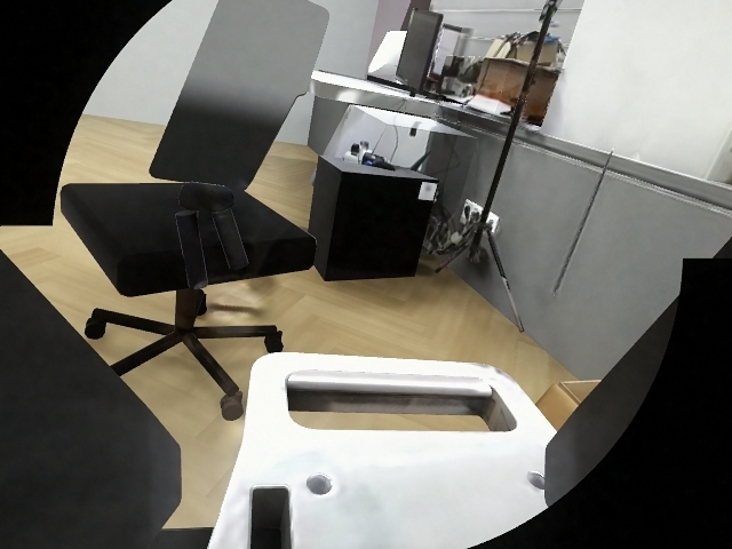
Operator: What's the forward offset of the spot at [440, 536] from the fingertips along the tool axis?
Robot: About 4.6 cm.
Operator: To line the hand up with the spot at [301, 482], how far left or right, and how far up or down?
Robot: 2.0 cm to the left and 2.8 cm down.
Operator: What is the forward (approach-axis) distance from the jaw tips to the spot at [301, 455]?
Robot: About 6.4 cm.
Operator: how far away is the spot at [301, 482] from the camera in this shot
Robot: About 15.1 cm.
Operator: Relative to the gripper's current aim, how far over and up or down is the spot at [440, 536]?
Robot: 2.3 cm to the right and 4.1 cm down.
Operator: Side of the spot at [301, 455] with respect to the end effector: left or right?
Robot: Left.
